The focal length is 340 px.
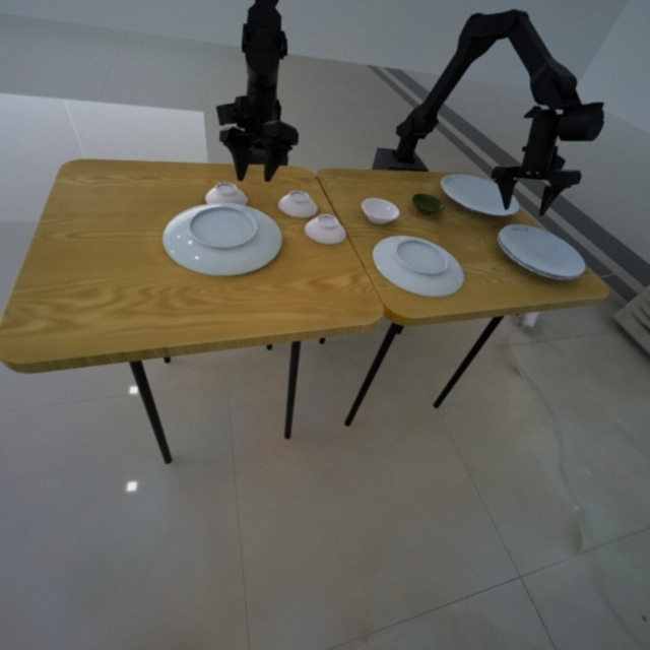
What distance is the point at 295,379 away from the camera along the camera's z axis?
2.986 ft

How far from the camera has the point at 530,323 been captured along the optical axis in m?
1.74

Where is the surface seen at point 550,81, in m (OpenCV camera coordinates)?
(0.458, -0.493, 0.695)

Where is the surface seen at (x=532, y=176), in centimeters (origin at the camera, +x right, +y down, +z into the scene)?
(48.0, -34.4, 79.1)

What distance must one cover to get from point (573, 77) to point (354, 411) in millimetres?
1015

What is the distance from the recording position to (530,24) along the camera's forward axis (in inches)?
29.06

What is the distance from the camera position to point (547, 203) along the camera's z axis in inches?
30.99

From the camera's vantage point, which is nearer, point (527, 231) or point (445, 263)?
point (445, 263)

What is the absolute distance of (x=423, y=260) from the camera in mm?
737

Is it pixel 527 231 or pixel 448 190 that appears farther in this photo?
pixel 448 190

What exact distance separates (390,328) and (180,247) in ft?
1.72

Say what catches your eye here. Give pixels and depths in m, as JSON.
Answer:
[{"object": "upright large white plate", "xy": [461, 189], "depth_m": 1.030}, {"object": "upright white bowl", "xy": [370, 207], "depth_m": 0.857}]

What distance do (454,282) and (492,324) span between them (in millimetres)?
369

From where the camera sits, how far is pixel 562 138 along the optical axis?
2.369 feet

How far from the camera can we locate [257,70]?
573 mm

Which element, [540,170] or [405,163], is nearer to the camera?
[540,170]

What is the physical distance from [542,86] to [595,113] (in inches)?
4.67

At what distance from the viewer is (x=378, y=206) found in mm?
865
